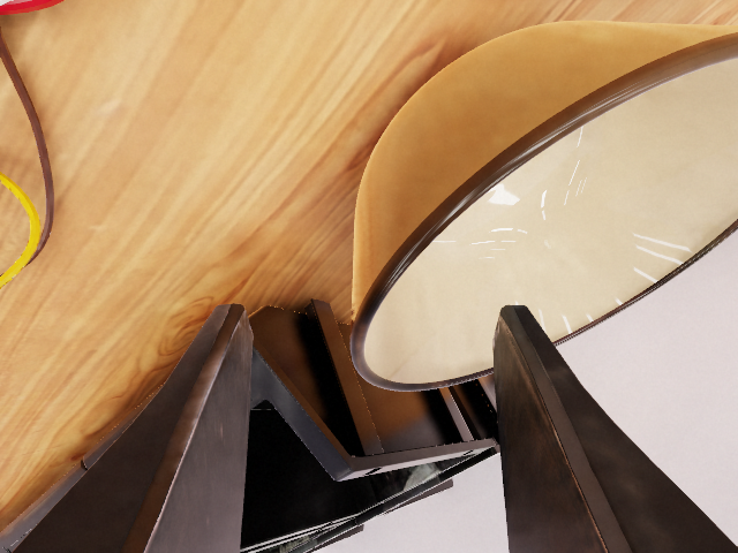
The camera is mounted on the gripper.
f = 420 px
Quick check: fingertips to point x=201, y=125, along the approach axis, how far, in centimetres? Round it.
Answer: 4
I want to know how far the yellow cable at x=29, y=206 is from the camera. Give it in centimetres. Round it.
Answer: 9
Determine whether the gripper is lined up with the brown cable at x=5, y=58 to a tolerance of 4 centimetres. Yes or no?
Answer: No
